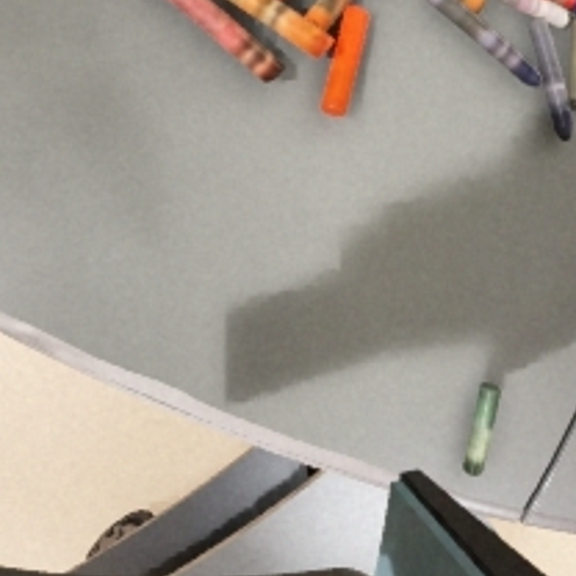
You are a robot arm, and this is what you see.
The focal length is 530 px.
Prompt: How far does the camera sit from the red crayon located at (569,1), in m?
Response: I'd say 0.168 meters.

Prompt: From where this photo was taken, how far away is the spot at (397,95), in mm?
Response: The depth is 164 millimeters.

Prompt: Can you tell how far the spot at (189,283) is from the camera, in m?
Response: 0.159 meters, roughly.

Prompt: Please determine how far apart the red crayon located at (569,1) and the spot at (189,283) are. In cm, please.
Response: Around 17.9 centimeters, point to point.

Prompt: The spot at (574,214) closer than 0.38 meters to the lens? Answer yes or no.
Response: yes

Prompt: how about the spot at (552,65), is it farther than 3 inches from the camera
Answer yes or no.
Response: yes

